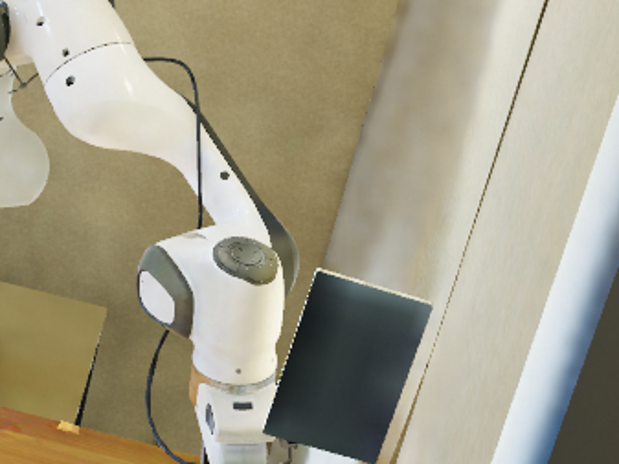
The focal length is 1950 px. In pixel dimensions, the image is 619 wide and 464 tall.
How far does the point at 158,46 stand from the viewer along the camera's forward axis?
9.397ft

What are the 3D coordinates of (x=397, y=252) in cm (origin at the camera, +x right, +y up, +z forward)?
(10.4, -2.4, 231.2)

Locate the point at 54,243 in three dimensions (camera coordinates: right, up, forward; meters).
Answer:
(-0.399, -0.017, 3.028)

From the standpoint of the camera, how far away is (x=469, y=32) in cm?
216.8

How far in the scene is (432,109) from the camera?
231.6 centimetres

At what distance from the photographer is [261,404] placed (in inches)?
78.32

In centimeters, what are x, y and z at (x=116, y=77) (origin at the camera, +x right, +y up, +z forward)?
(-20.5, 16.4, 206.6)

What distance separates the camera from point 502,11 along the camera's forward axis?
1982 mm

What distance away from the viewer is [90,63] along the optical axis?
6.771ft

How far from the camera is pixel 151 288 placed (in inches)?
79.49

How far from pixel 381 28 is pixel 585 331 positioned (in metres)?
1.922

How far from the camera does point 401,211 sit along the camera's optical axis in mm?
2363

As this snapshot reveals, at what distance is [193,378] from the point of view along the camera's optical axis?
79.35 inches
